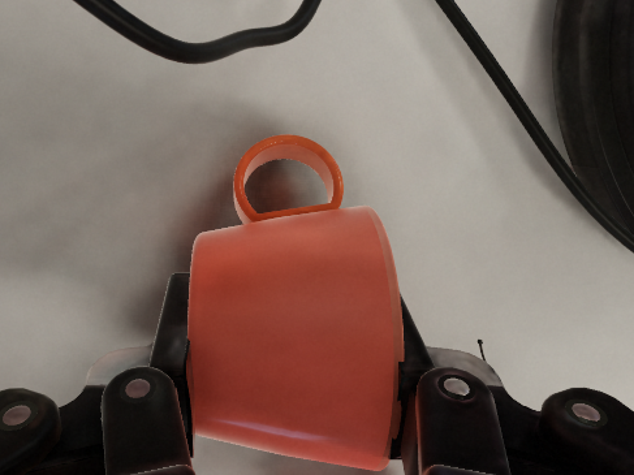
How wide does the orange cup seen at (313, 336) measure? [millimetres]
about 41 millimetres
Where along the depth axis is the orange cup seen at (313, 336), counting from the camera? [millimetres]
about 110 millimetres
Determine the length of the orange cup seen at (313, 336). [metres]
about 0.072 metres
